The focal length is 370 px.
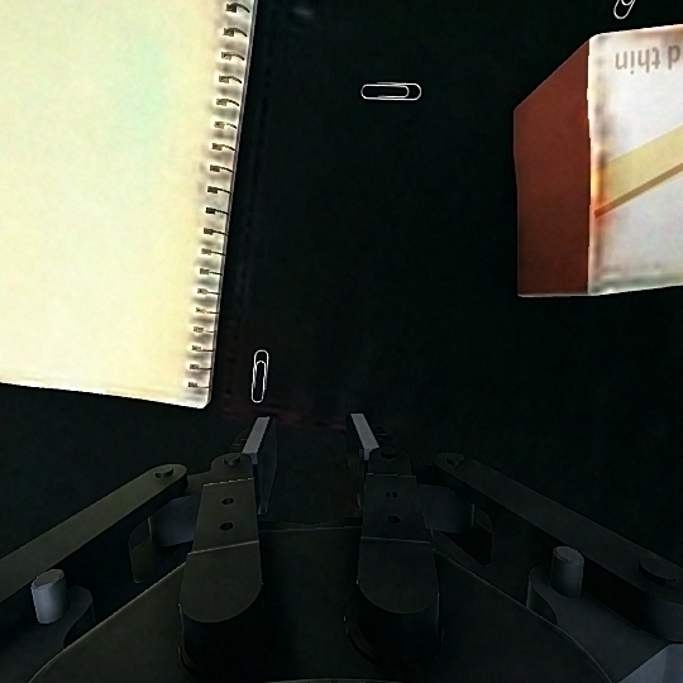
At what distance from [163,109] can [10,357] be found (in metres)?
0.137

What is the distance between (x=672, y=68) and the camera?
13.9 centimetres

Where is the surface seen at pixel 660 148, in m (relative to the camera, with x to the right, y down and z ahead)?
(0.112, -0.068, 0.142)

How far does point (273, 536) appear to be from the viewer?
0.248 ft

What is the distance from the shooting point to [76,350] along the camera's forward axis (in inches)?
6.67

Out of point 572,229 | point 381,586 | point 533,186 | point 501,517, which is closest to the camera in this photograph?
point 381,586

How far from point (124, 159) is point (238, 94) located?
5.9 cm

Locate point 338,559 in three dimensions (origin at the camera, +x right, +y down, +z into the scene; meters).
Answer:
(-0.001, 0.043, 0.069)

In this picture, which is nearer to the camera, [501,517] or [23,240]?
[501,517]

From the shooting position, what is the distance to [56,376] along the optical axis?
0.557 feet

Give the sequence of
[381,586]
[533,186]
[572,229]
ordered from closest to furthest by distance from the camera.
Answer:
[381,586] → [572,229] → [533,186]

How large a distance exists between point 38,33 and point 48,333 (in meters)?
0.128

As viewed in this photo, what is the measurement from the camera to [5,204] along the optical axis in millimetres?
160

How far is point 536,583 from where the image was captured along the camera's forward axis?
0.072 m

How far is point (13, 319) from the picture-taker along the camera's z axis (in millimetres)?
165

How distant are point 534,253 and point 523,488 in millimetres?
121

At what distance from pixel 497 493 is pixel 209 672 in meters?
0.071

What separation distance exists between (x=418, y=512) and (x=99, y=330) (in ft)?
0.550

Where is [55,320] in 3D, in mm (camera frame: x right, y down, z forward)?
(-137, -9, 167)

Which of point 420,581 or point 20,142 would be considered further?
point 20,142

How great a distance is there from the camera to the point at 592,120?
13.9 centimetres

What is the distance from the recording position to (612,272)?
0.146 meters
